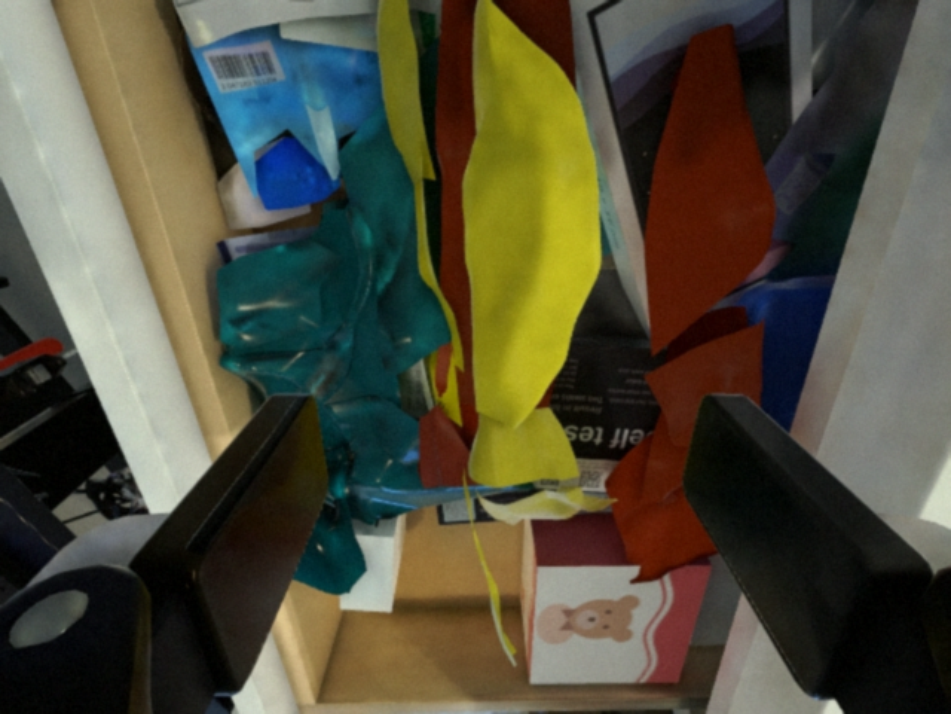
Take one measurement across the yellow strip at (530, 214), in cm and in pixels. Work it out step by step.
Real size ~ 16.2 cm
Edges: (527, 37), (537, 480)
Size in pixels = sqrt((537 - 527)**2 + (480 - 37)**2) = 443 px
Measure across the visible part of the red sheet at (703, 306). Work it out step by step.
Real size ~ 28.4 cm
Edges: (662, 577), (739, 75)
Size in pixels = sqrt((739 - 662)**2 + (577 - 75)**2) = 508 px
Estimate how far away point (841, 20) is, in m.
0.198
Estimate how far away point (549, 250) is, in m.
0.145
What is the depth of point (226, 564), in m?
0.051
